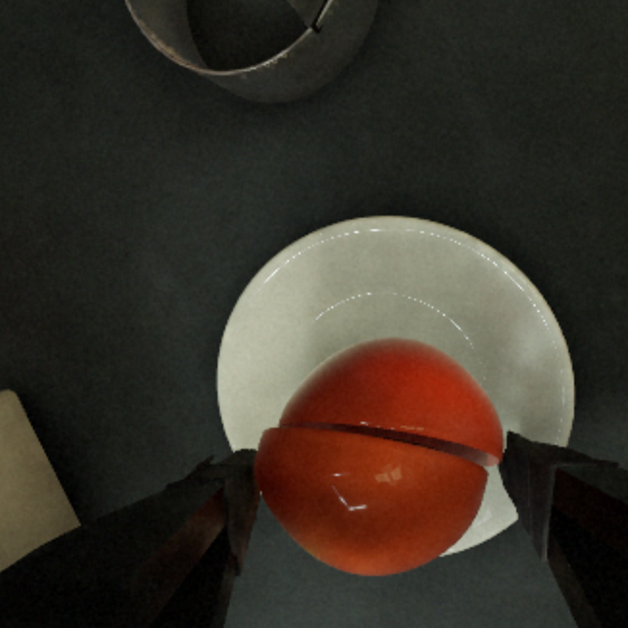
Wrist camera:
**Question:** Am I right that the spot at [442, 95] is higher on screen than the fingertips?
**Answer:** yes

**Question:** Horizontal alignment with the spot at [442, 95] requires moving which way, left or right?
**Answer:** right

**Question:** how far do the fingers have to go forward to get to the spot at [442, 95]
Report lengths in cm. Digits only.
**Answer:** 4.1

